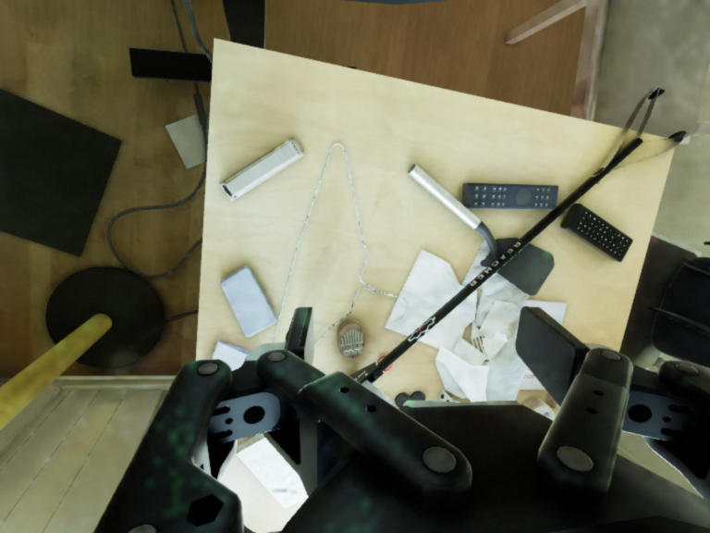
1. which of point column 56, row 485 and point column 5, row 230 does the camera see from farther away
point column 5, row 230
2. How much deeper does the small black remote located at column 603, row 243 sit in the image than the grey stapler located at column 248, row 176? Report lengths in cm. Just the number.
20.1
3. Roughly how much farther back than the grey eraser located at column 240, row 290 is the barrier post located at column 111, row 326? Report lengths in cm. Just the number.
62.5
4. I wonder if point column 618, row 250 is further away from the camera than point column 543, row 61. Answer yes or no.
no
5. I'd like to know the distance between the barrier post located at column 111, row 326 and the small black remote located at column 603, row 243. Report lengths in cm. Just the number.
139.7
